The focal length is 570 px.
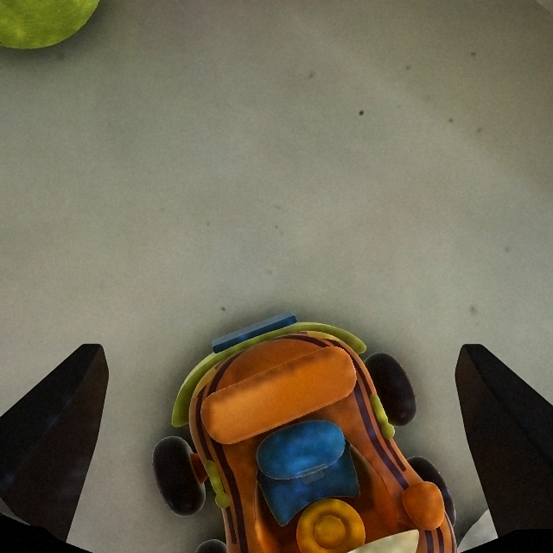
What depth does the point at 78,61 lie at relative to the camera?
0.22 m

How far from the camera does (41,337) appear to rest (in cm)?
22.1

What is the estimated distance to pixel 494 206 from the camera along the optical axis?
0.24 meters

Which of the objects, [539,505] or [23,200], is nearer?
[539,505]

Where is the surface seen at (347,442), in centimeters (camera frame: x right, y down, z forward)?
(2.3, 5.5, 18.6)

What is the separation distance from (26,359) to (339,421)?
12.4 centimetres

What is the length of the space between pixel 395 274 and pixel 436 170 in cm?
4.7

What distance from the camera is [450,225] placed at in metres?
0.24

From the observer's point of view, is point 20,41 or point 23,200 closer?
point 20,41

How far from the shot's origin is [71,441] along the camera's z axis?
0.357 ft

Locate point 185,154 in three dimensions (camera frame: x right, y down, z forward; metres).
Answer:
(-0.037, -0.049, 0.227)

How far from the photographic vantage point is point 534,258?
24.0cm

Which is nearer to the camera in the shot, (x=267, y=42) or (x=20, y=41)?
(x=20, y=41)

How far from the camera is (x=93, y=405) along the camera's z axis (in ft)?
0.39

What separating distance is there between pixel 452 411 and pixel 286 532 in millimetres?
87

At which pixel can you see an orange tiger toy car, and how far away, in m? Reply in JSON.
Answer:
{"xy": [288, 470], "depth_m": 0.173}

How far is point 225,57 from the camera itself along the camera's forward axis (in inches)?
9.05

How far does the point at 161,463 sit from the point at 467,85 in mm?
194
